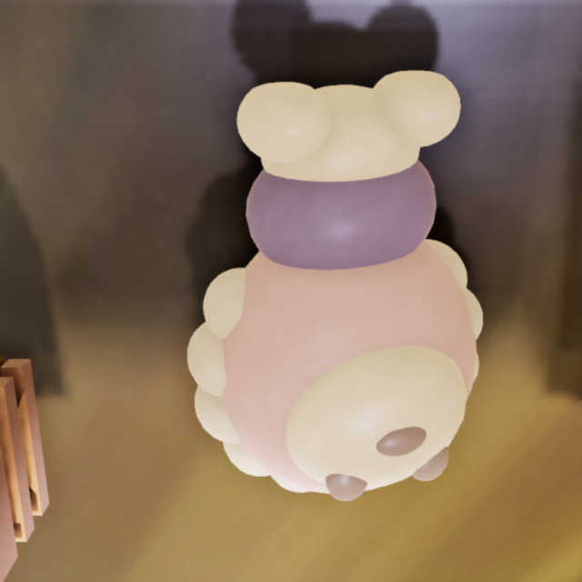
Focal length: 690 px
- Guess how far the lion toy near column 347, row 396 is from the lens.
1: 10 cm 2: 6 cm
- 2
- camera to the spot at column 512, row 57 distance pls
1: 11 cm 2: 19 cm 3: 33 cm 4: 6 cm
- 4
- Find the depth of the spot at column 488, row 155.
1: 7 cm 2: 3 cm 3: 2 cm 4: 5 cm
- 1
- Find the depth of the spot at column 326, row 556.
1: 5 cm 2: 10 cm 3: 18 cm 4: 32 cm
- 2
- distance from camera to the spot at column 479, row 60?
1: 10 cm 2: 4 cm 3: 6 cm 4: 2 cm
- 3
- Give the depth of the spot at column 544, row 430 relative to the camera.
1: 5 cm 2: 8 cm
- 2
